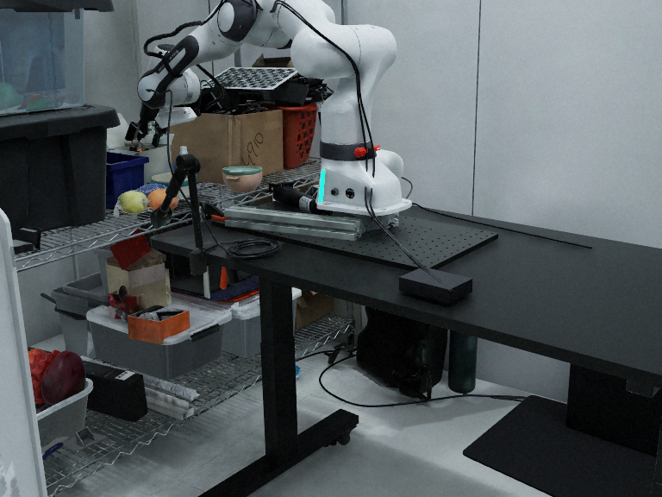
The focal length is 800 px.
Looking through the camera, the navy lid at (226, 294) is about 2.63 m away.
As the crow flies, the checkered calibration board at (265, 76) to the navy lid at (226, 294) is 0.74 m.
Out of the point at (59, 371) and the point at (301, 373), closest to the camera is the point at (59, 371).
